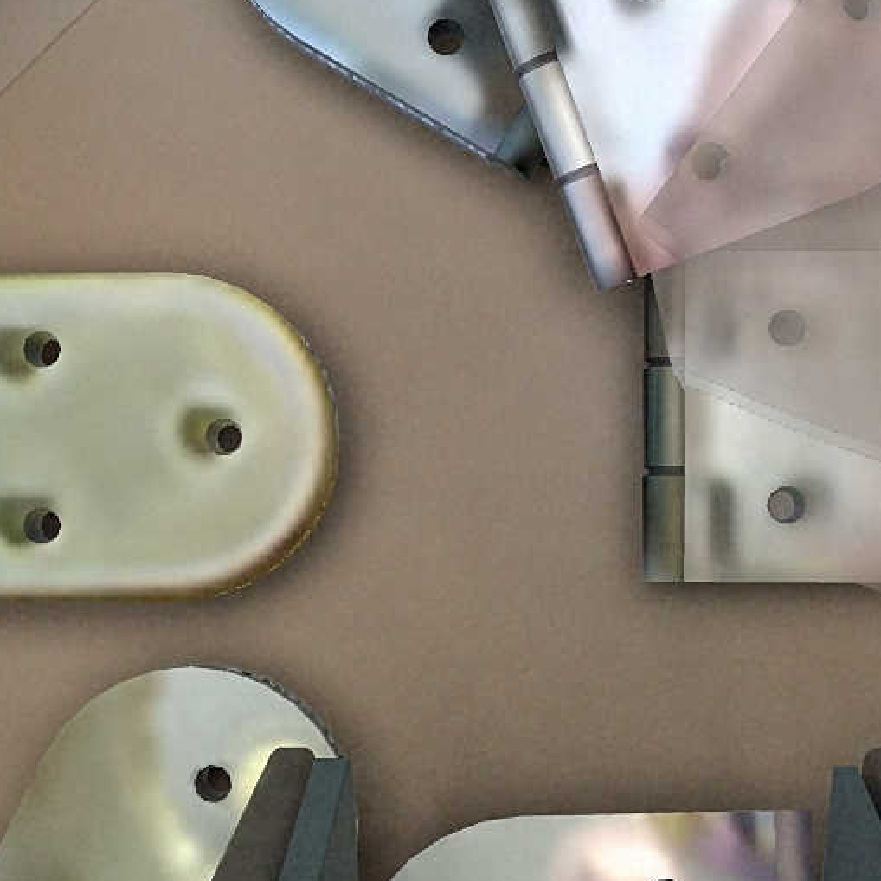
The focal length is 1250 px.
> What's the spacing between the jaw tips and the silver hinge at column 703, row 445 in m? Digits only.
0.041
> In the wrist cam view, is the hinge at column 137, row 450 up or down from where the gripper points, and by how much in m? Digits only. Count down as positive.
-0.030
> Estimate how much forward motion is left before the fingertips come level with the hinge at column 137, row 450. Measure in m. Digits only.
0.025
> Which way to the hinge at column 137, row 450 from the tool tip, left or right?
left
